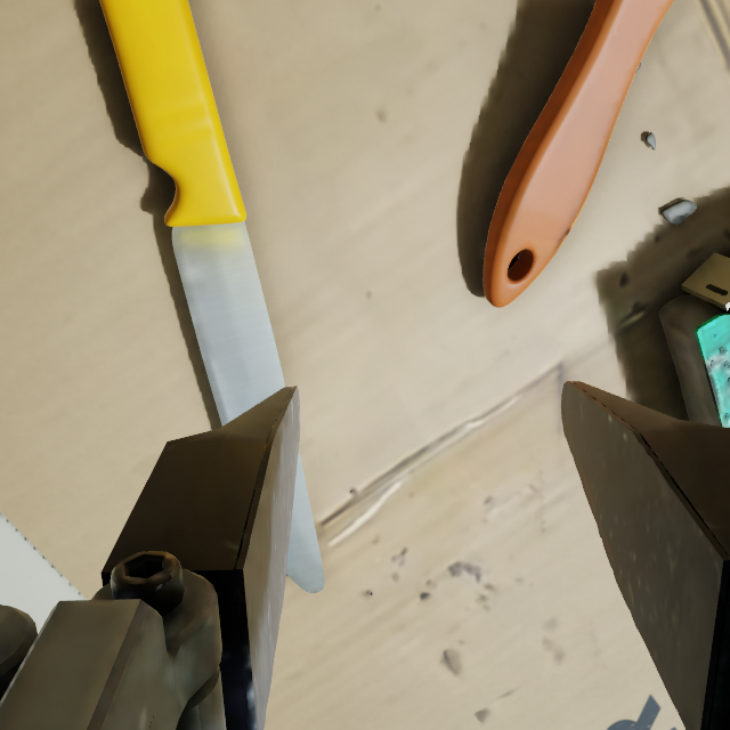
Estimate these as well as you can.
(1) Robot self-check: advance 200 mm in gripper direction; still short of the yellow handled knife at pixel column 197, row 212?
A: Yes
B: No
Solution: B: No
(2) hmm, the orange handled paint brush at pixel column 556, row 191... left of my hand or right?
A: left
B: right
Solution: B: right
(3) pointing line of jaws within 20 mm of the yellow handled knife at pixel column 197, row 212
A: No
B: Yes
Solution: A: No
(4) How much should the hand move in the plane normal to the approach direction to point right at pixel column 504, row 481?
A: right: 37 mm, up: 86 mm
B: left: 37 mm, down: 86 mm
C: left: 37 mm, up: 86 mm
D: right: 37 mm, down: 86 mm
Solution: D: right: 37 mm, down: 86 mm
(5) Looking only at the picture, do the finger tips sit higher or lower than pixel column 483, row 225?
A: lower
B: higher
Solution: A: lower
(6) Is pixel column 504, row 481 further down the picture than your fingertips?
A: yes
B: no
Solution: A: yes
